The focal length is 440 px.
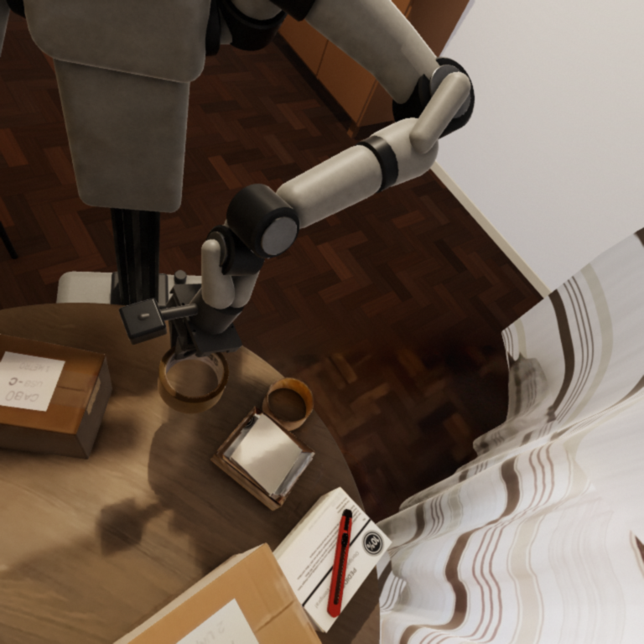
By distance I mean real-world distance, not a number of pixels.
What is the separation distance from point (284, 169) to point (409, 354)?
3.608ft

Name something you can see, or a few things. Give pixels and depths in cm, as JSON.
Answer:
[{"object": "red utility knife", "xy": [341, 538], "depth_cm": 61.1}, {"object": "brown packing tape roll", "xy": [221, 364], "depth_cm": 62.8}]

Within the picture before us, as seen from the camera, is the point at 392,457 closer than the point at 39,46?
No

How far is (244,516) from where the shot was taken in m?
0.664

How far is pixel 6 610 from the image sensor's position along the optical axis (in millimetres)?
531

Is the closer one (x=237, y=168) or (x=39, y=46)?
(x=39, y=46)

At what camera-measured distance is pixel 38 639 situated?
52.7 cm

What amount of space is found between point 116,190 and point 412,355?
139.4 centimetres

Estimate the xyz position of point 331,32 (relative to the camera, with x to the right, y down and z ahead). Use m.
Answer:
(0.011, -0.335, 0.510)

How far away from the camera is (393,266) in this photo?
2.104m

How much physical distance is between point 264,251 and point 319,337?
131.2cm

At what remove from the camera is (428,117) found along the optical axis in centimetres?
51.4

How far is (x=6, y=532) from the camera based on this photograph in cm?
56.6

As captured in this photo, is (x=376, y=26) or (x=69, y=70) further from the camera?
(x=69, y=70)

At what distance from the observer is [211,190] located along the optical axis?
1.975 metres

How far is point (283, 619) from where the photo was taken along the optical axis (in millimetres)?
396

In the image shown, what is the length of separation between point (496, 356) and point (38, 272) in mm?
1884

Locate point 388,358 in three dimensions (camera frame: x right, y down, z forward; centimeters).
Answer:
(27.6, 15.1, 183.1)
